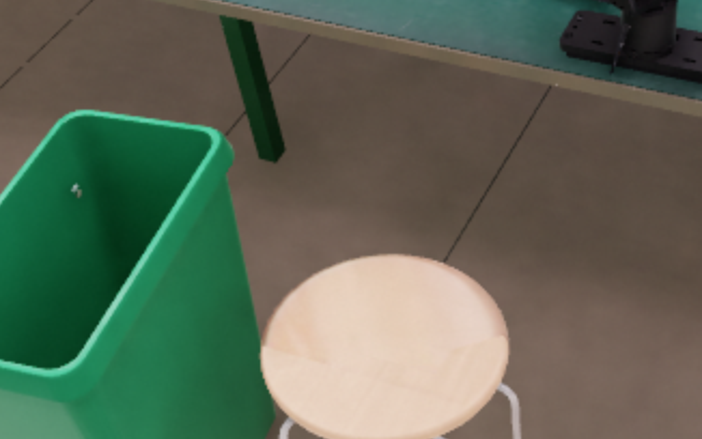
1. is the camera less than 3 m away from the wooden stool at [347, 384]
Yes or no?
yes
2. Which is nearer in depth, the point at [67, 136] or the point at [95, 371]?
the point at [95, 371]
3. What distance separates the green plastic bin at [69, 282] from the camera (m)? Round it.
About 1.8 m.
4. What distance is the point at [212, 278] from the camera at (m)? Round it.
The point at [212, 278] sits about 1.7 m away.
